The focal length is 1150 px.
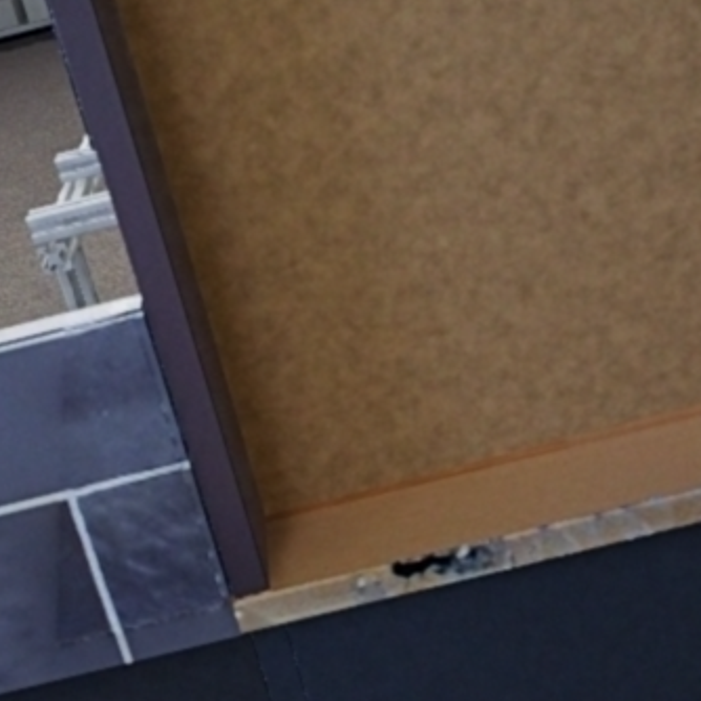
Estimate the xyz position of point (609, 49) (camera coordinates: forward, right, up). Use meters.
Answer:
(0.334, 0.076, 0.089)

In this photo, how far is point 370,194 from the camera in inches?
13.50

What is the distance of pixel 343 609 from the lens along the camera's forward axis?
36.7 centimetres

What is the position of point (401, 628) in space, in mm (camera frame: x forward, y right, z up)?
(372, 15, -85)

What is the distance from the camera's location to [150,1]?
31.0 centimetres

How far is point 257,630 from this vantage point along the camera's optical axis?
0.367m

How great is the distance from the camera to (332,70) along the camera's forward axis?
325mm

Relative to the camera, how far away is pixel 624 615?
379mm

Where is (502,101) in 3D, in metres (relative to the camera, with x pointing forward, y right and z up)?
(0.336, 0.045, 0.074)

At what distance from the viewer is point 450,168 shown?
34.3 centimetres

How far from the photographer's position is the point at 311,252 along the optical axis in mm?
348

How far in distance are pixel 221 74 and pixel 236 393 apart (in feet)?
0.334

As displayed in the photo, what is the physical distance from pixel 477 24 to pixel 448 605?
17.8 cm

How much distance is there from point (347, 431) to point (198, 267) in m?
0.074

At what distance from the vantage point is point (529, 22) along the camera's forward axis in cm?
32.7
